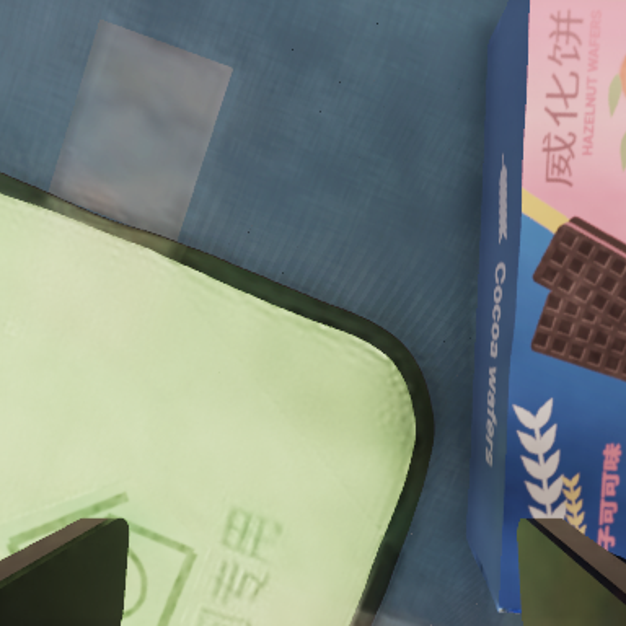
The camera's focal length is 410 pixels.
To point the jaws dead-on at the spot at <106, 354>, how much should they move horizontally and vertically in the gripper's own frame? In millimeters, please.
96 millimeters left and 44 millimeters up
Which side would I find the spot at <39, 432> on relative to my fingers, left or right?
left
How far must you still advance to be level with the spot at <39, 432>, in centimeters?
9 centimeters
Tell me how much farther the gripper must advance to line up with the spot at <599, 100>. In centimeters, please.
3 centimeters
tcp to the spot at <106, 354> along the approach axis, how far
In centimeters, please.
8 centimeters
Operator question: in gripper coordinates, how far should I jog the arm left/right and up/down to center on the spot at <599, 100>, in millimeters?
80 millimeters right and 119 millimeters up
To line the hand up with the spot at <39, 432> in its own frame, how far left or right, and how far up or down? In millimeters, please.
124 millimeters left and 13 millimeters up
